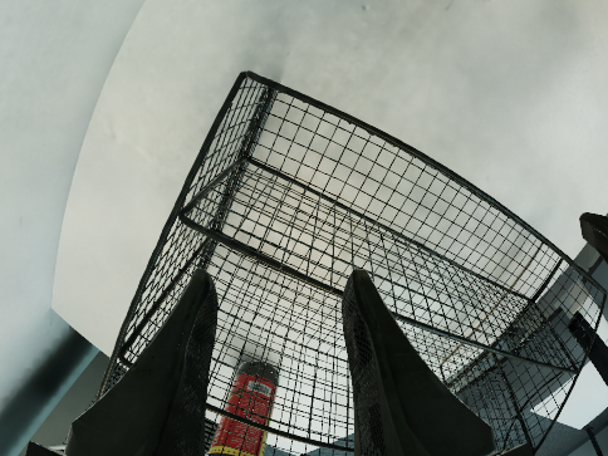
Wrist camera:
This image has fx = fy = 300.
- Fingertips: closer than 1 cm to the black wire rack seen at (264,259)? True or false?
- false
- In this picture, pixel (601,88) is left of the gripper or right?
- right
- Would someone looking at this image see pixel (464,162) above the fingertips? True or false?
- true
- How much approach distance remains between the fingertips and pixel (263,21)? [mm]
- 220 mm
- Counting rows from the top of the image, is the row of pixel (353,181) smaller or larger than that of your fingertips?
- smaller
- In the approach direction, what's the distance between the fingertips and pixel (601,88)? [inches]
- 6.3 in
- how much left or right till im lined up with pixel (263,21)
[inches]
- left: 0.6 in
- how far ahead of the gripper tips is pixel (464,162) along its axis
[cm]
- 15.4 cm
